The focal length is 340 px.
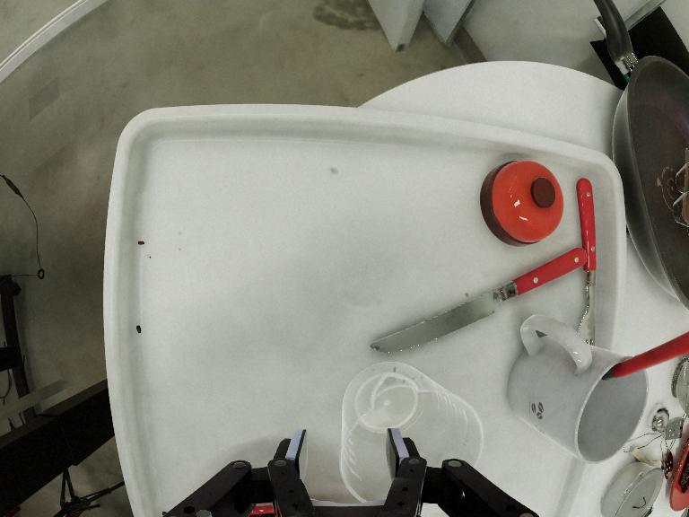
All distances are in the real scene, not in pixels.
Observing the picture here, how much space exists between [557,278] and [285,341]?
237 mm

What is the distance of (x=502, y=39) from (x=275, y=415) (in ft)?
3.630

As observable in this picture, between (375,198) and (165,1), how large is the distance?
1.444 metres

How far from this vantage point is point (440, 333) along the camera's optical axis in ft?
0.805

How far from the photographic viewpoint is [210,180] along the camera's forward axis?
0.244 metres

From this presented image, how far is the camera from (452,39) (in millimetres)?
975

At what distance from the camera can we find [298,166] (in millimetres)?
249

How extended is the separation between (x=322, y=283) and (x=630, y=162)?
0.985 ft

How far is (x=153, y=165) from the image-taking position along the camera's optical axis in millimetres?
241

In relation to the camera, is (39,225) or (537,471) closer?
(537,471)

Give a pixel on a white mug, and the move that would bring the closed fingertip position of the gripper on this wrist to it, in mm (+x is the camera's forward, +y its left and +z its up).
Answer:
[552,393], offset (12, -143, 13)

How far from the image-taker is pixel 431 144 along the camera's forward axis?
252mm

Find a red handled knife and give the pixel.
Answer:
(419, 334)

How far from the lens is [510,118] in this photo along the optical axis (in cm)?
26.9

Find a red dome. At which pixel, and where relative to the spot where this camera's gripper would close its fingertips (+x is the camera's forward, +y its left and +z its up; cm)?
[509, 204], offset (4.5, -11.8, 14.6)

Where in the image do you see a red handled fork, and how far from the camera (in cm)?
(589, 246), 25.4 cm

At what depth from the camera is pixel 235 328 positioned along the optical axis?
9.50 inches

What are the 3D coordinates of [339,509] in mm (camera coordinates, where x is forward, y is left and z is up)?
(103, 2, -93)

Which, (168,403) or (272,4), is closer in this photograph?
(168,403)

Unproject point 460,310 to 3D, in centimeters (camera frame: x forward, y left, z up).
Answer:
(24.9, -8.9, -4.0)

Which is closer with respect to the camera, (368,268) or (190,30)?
(368,268)

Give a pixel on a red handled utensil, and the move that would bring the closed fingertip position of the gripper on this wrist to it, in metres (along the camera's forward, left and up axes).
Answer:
[645, 357], offset (-0.040, -0.178, 0.048)
